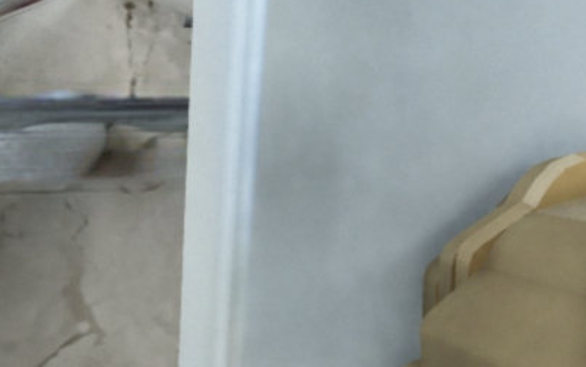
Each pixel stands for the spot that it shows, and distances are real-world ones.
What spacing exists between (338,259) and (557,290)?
7.3 centimetres

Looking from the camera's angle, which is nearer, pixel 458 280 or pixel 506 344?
pixel 506 344

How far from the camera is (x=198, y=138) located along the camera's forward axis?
0.914ft

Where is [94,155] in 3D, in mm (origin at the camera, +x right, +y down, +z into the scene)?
(-243, -34, 988)

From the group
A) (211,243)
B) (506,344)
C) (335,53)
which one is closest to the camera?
(506,344)

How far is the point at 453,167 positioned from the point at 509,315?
62 millimetres

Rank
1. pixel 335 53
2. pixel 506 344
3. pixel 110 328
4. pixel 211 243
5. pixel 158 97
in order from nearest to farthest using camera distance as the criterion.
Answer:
pixel 506 344
pixel 335 53
pixel 211 243
pixel 158 97
pixel 110 328

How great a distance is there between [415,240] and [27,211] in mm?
787

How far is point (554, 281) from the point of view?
23.5cm

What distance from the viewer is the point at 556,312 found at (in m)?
0.225

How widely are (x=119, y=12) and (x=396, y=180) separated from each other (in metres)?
0.746

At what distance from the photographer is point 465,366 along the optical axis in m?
0.242

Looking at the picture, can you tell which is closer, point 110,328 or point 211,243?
point 211,243

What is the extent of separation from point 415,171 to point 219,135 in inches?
2.66

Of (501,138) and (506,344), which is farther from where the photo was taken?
(501,138)

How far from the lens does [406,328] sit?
0.956 feet

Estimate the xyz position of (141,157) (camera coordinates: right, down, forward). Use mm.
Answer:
(-190, -33, 1010)

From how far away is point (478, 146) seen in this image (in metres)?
0.280

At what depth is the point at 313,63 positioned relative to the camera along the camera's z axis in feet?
0.816

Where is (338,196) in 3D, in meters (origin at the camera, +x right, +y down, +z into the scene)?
(0.015, 0.004, 0.266)

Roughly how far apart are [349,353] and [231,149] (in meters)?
0.086

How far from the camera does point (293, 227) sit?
10.35 inches

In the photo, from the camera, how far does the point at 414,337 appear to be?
0.294 m
